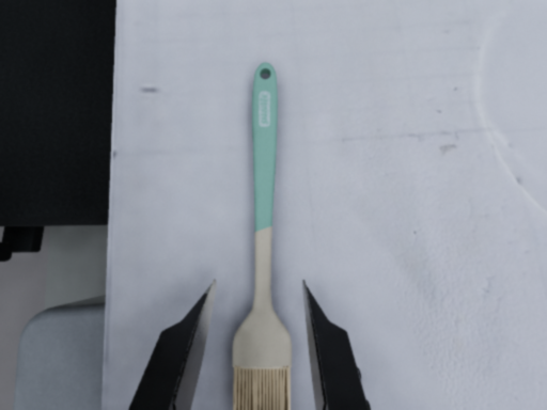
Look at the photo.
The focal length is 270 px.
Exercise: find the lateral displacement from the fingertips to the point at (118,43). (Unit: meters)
0.098m left
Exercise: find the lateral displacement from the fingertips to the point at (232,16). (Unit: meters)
0.021m left
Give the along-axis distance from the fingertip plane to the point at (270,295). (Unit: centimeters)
1.2cm
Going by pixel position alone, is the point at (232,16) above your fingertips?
Yes
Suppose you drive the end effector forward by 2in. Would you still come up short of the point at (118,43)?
Yes
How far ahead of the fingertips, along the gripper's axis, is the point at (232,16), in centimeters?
12.6cm
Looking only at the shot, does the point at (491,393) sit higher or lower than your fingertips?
Lower
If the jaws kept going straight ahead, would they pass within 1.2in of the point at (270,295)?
Yes
